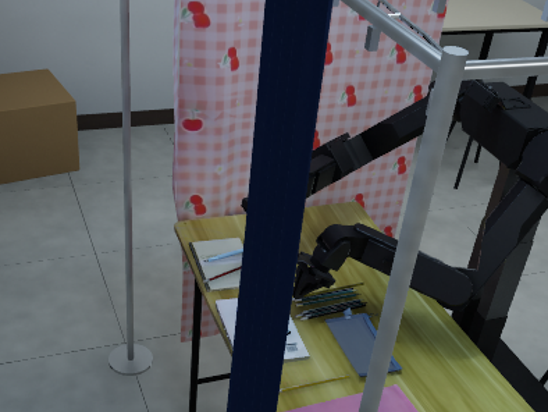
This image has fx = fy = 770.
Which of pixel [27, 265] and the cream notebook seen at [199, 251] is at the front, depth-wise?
cream notebook seen at [199, 251]

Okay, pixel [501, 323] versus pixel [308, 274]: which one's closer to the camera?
pixel [308, 274]

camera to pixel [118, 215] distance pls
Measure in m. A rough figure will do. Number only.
3.6

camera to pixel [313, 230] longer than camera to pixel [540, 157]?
yes

